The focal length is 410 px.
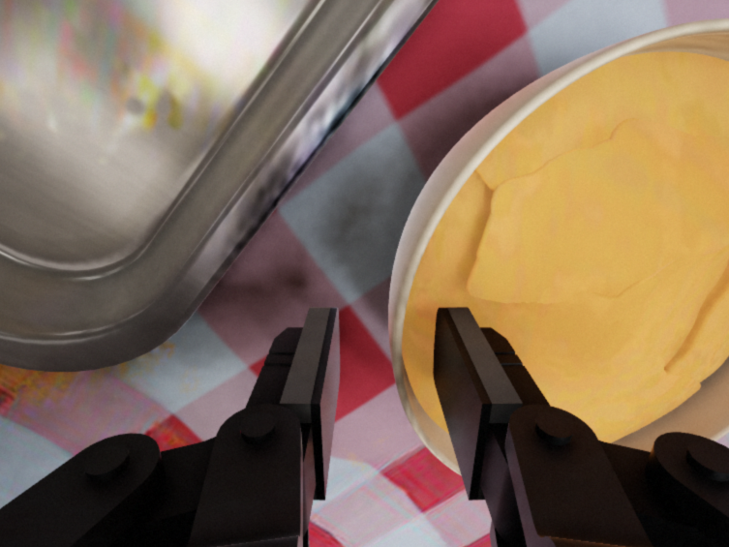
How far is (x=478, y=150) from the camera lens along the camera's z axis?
0.239 feet

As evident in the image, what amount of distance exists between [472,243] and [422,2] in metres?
0.06

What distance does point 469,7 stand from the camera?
0.12 meters

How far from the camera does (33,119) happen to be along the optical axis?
0.11 meters

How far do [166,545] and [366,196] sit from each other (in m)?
0.10

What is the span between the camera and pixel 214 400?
0.15m

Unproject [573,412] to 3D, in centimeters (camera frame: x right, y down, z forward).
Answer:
(5.9, 4.0, 11.6)

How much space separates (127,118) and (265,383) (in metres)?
0.09

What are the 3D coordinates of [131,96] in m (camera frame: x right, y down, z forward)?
(-0.062, -0.047, 0.109)

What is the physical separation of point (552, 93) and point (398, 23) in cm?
4.6

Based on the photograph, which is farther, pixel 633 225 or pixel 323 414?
pixel 633 225

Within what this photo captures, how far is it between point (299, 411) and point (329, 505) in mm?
151

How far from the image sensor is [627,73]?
85 millimetres

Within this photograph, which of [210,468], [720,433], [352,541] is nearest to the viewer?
[210,468]

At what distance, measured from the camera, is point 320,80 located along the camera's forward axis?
3.95 inches

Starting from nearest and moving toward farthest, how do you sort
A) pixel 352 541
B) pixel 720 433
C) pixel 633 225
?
1. pixel 633 225
2. pixel 720 433
3. pixel 352 541

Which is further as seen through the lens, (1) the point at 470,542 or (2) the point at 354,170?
(1) the point at 470,542

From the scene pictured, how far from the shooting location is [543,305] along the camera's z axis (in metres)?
0.10

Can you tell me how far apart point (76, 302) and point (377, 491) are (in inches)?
5.86

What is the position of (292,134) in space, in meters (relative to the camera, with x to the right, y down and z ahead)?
(-0.018, -0.035, 0.104)

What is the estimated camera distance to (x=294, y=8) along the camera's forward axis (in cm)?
10.8

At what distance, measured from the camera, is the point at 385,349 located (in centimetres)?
15.9

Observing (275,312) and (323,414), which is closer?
(323,414)
